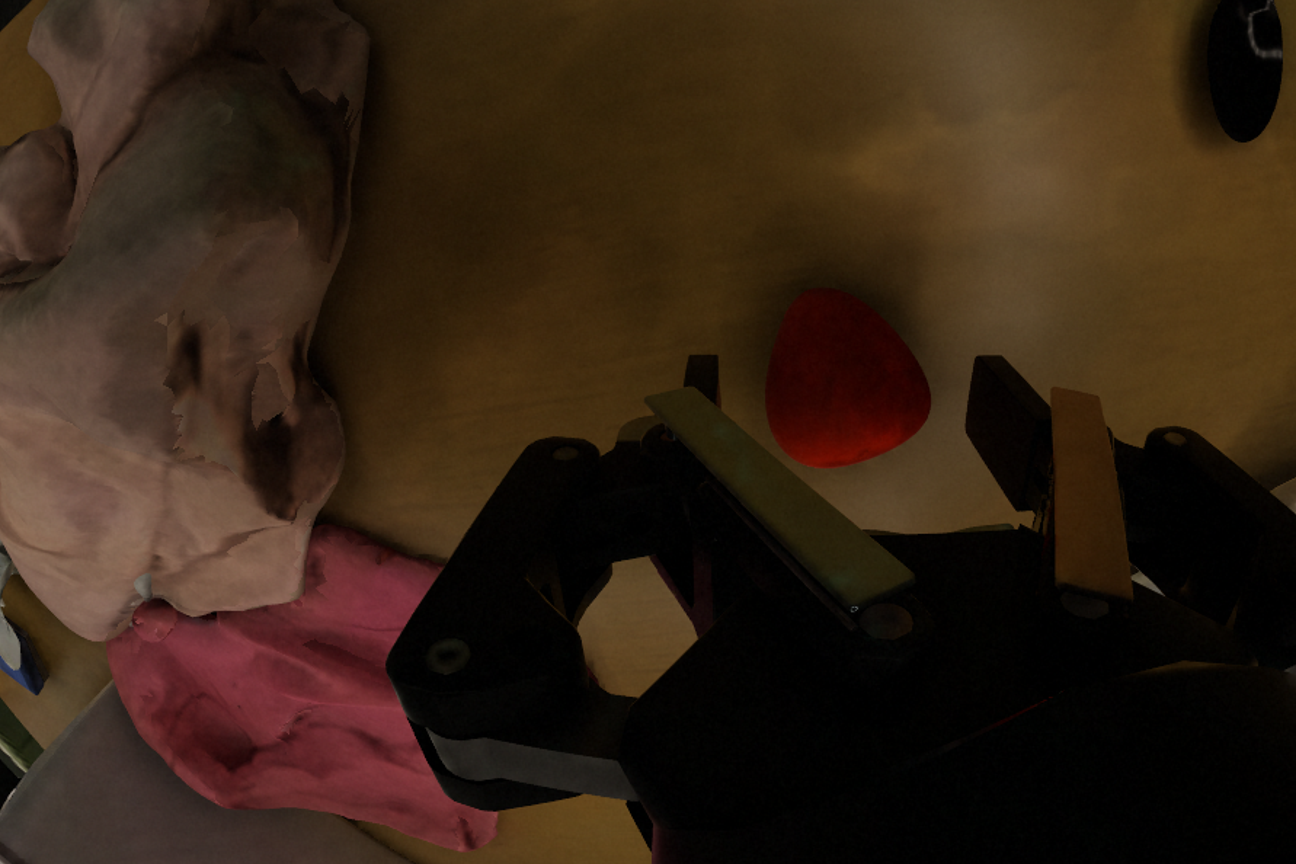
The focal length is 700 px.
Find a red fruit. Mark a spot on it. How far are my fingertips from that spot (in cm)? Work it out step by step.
Where the fingertips would meet: at (843, 383), depth ≈ 17.2 cm
Red fruit: at (861, 403), depth ≈ 16.0 cm
Forward = object depth − fingertip depth = 16.0 − 17.2 = -1.2 cm
Right of the fingertips ≈ 0.2 cm
Down from the fingertips ≈ 0.4 cm
Distance = √(forward² + right² + down²) = √((-1.2)² + 0.2² + 0.4²) = 1.3 cm
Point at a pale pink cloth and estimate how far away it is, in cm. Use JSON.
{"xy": [98, 397], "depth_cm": 10.2}
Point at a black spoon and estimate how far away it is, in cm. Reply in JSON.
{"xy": [1250, 9], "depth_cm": 15.3}
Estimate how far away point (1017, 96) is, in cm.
17.1
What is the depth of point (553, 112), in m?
0.173
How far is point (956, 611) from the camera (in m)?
0.082
